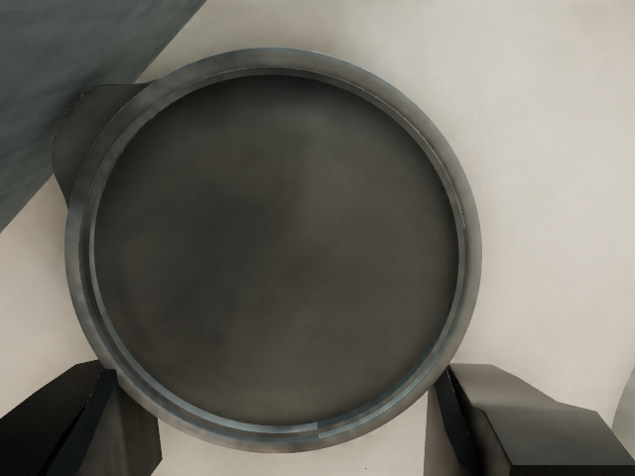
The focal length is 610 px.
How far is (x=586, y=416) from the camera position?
7.6 cm

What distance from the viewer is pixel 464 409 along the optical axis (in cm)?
9.2

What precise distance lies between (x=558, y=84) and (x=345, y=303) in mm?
59

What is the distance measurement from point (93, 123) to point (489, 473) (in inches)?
2.80

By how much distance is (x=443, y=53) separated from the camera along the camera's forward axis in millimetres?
112

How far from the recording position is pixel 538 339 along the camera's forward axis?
0.132m

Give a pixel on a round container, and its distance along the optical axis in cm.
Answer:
(317,193), 9.2 cm

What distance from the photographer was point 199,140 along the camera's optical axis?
89 mm

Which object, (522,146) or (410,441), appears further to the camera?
(410,441)

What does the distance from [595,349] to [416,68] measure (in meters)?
0.073

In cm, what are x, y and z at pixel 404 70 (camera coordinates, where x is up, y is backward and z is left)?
(3.1, -11.3, -1.6)

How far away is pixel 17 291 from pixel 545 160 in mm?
112

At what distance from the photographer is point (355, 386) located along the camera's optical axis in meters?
0.103

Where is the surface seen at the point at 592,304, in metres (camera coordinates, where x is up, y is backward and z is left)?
(-0.014, -0.128, -0.059)

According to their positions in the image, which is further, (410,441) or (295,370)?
(410,441)

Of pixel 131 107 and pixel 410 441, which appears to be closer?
pixel 131 107

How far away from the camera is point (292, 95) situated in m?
0.087

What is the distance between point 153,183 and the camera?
0.301 feet
